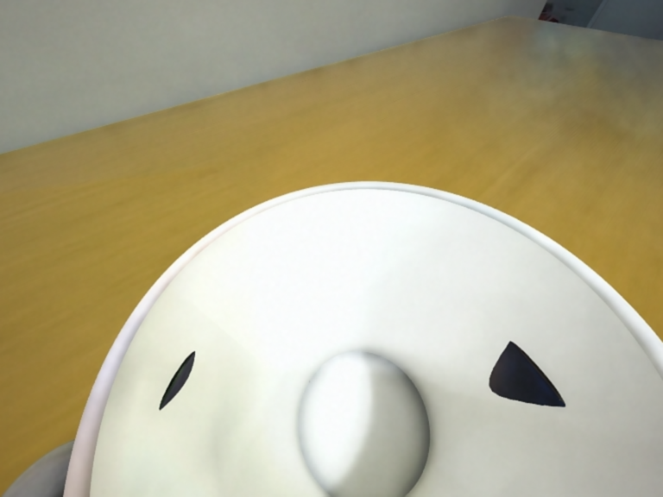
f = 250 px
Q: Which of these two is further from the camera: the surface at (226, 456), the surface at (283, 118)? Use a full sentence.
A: As for the surface at (226, 456) and the surface at (283, 118), the farther away is the surface at (283, 118).
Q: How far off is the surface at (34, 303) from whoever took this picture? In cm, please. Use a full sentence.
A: The distance from the camera to the surface at (34, 303) is 22.5cm.
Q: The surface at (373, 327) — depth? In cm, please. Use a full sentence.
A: The distance between the lens and the surface at (373, 327) is 11.9cm.
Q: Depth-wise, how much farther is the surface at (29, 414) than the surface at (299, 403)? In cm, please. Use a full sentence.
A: The depth of the surface at (29, 414) minus the depth of the surface at (299, 403) comes out to 5.0cm.
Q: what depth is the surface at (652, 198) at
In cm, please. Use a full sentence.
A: The estimated depth of the surface at (652, 198) from the camera is 33.2cm.
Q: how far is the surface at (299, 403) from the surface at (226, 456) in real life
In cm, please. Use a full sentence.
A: The actual distance between the surface at (226, 456) and the surface at (299, 403) is close to 6.8cm.
